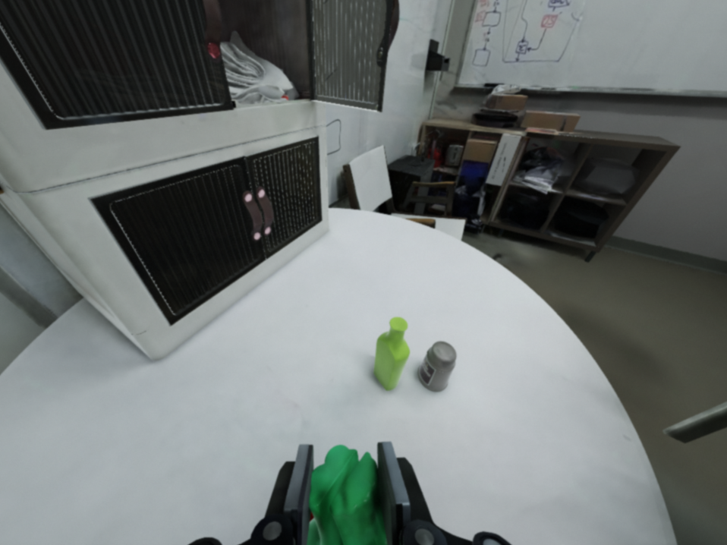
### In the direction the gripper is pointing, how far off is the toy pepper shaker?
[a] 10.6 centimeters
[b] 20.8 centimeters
[b] 20.8 centimeters

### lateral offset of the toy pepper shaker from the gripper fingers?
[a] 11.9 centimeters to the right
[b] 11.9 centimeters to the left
[a] 11.9 centimeters to the right

